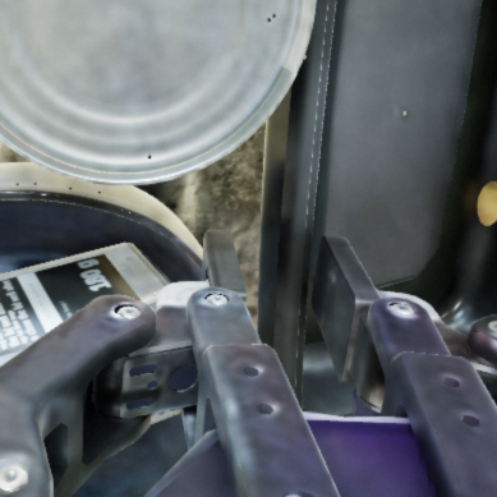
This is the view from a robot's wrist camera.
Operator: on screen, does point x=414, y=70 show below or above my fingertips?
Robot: above
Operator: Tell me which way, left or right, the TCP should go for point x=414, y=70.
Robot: right
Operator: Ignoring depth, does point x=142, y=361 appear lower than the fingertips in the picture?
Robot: yes
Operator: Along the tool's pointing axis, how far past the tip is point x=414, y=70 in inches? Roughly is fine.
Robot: 3 inches
